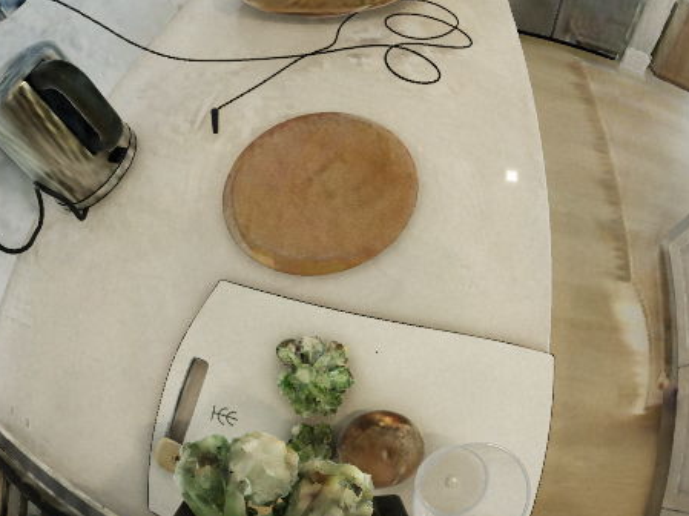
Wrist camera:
Out of the black cable near [215, 112] and the broccoli floret near [323, 375], the one further from the camera is the black cable.
From where the picture was taken, the steel electric kettle near [49, 91] is about 26 centimeters away.
The round brown trivet is approximately 19 centimeters in width.
